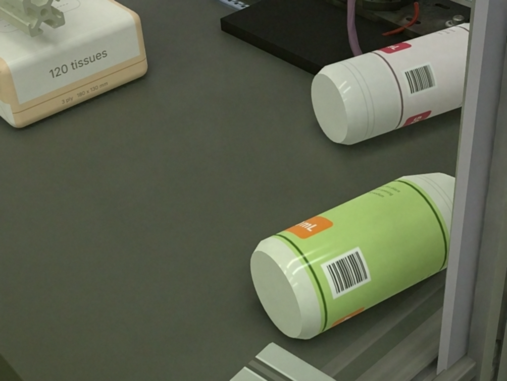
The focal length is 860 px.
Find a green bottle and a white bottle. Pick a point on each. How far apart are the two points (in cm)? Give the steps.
Green bottle: pixel (367, 249), depth ≈ 46.3 cm
White bottle: pixel (391, 93), depth ≈ 60.4 cm
Offset in the image plane ≈ 10.6 cm
Depth offset = 60.4 − 46.3 = 14.1 cm
Straight-line distance = √(offset in the image plane² + depth offset²) = √(10.6² + 14.1²) = 17.6 cm
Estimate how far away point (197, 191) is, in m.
0.60
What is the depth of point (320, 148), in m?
0.64
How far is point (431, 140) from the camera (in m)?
0.63
